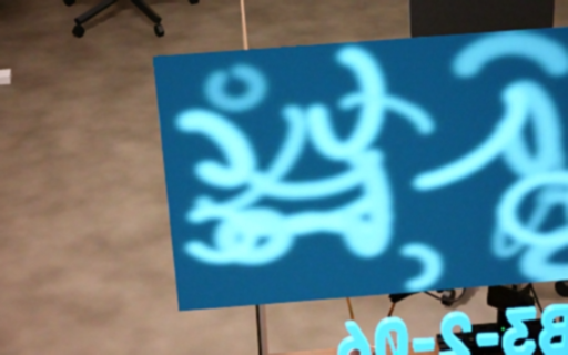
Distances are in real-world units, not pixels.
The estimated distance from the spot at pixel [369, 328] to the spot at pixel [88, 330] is 87 cm.
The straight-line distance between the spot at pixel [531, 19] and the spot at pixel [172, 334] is 149 cm.
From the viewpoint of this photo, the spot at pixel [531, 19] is 408 cm away.
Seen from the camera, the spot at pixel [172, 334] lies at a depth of 397 cm.
